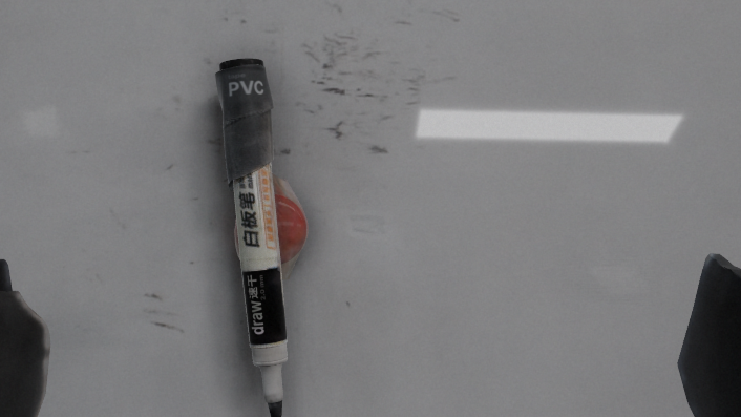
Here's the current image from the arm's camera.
Which is nearer the gripper: point column 458, row 416, or the whiteboard marker @ column 261, row 227?
=> The closer one is the whiteboard marker @ column 261, row 227.
Determine the left-right offset of point column 192, row 284 from the fingertips. Measure in centimeters.
=> Around 6.9 centimetres left.
Would you say point column 365, row 104 is less than 40 centimetres from the gripper's fingertips? Reply YES or NO.
=> YES
if the hand moves 26 centimetres straight ahead, does it still fall short of point column 192, row 284
Reply YES or NO.
=> NO
